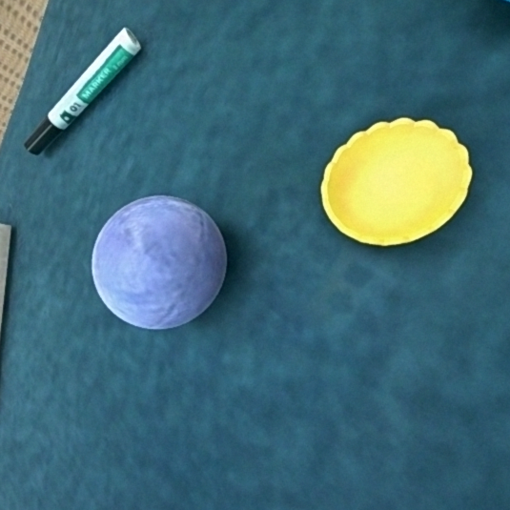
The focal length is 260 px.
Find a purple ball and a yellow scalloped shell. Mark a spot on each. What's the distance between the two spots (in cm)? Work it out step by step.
Purple ball: at (165, 240), depth ~ 10.0 cm
Yellow scalloped shell: at (368, 184), depth ~ 11.5 cm
Gap across the image ~ 8.9 cm
Depth gap = 11.5 - 10.0 = 1.5 cm
Straight-line distance = sqrt(gap across the image**2 + depth gap**2) = sqrt(8.9**2 + 1.5**2) = 9.0 cm
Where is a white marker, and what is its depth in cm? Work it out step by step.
Position in the image: (65, 113)
Edges: (54, 124), (134, 36)
Apparent span = sqrt((134 - 54)**2 + (124 - 36)**2) = 119 px
Actual span ~ 9.9 cm
Distance = focal length * actual span / apparent span = 260 * 9.9 / 119 = 21.6 cm
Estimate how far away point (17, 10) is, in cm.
48.5
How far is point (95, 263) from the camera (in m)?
0.11
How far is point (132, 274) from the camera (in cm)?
9.9
